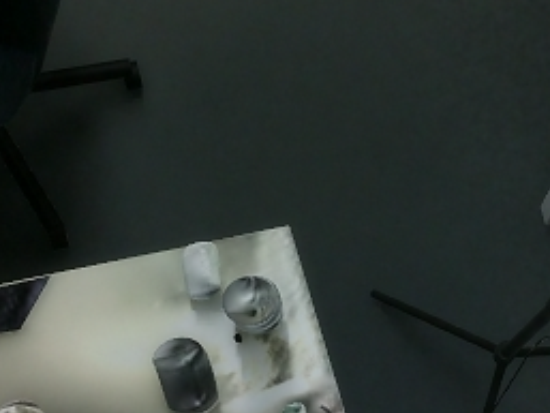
**how far between the small white container seen at (x=206, y=262) and the silvery grey container seen at (x=251, y=304)
In centimetres, please.**
They're about 14 cm apart.

**Could you estimate how far the dark grey container seen at (x=193, y=379) is from the camera, in centimetres?**
Around 201 cm.

**Which is nearer to the camera, would you say: the silvery grey container seen at (x=251, y=304) or the surface at (x=465, y=1)?**
The silvery grey container seen at (x=251, y=304) is nearer.

**Give the depth of the small white container seen at (x=206, y=262) relative to the camera. In centimetres, please.**
Roughly 207 cm.

**Distance between the dark grey container seen at (x=193, y=379) and the surface at (x=465, y=1) please
In centimetres, please.**
roughly 131 cm

